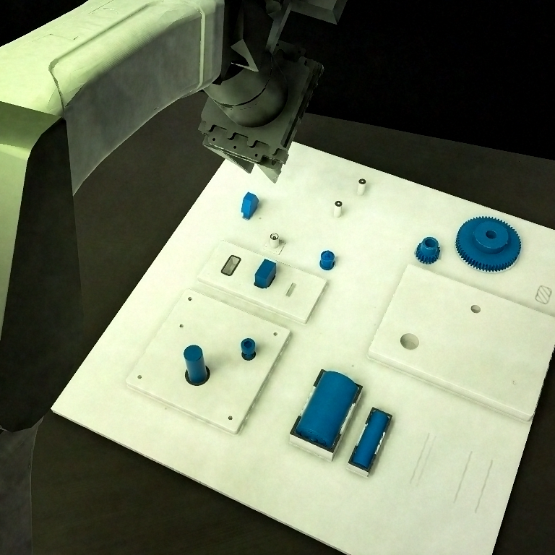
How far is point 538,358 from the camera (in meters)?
0.645

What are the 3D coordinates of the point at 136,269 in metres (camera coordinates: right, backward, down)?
(-0.142, -0.728, -0.008)

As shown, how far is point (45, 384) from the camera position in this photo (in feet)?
0.978

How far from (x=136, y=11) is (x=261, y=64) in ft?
0.553

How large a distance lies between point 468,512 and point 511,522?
0.118 feet

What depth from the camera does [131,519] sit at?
59.0cm

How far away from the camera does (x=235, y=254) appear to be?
718mm

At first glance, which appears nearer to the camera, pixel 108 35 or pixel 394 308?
pixel 108 35

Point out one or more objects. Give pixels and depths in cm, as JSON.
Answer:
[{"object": "thin blue cylinder", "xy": [380, 420], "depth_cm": 61.2}, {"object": "blue rectangular block", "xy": [265, 270], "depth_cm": 68.7}, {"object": "large blue cylinder", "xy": [336, 385], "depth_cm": 61.1}]

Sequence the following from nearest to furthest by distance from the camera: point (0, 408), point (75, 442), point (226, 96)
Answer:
1. point (0, 408)
2. point (226, 96)
3. point (75, 442)

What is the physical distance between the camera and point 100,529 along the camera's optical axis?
1.923ft

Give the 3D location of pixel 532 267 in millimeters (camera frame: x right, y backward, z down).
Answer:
(251, -716, -10)

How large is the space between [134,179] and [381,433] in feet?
1.274

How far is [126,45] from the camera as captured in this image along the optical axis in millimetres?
332

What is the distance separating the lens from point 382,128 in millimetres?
834

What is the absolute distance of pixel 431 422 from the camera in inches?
24.69

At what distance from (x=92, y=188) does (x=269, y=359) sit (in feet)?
0.957

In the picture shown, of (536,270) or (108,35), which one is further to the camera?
(536,270)
